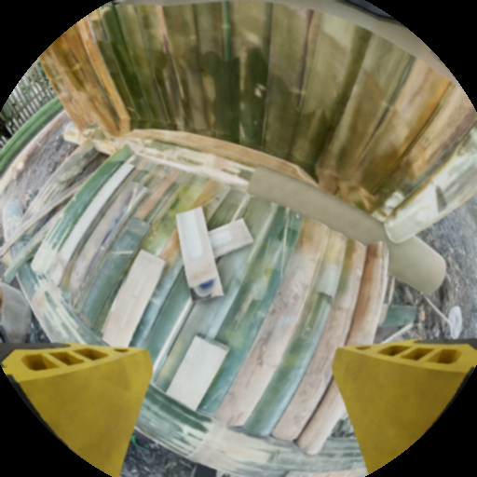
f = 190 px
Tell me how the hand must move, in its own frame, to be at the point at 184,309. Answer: Left by 8.3 cm / down by 5.7 cm / forward by 19.2 cm
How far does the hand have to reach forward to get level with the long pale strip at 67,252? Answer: Approximately 20.7 cm
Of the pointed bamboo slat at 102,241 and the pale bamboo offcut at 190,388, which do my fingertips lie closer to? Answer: The pale bamboo offcut
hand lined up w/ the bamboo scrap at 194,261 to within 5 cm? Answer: No
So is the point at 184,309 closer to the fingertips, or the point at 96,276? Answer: The point at 184,309
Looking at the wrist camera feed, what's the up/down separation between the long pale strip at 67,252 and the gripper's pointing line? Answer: Up by 2.2 cm
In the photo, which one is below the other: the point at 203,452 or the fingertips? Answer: The point at 203,452
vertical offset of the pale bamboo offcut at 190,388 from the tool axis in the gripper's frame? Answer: Down by 16.3 cm
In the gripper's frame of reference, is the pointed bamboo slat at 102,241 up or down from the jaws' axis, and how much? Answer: Up by 4.4 cm
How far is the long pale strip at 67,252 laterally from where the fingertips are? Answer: Left by 35.9 cm
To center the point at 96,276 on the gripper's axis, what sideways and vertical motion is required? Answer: Left by 26.3 cm / down by 1.9 cm
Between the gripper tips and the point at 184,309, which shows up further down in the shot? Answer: The gripper tips
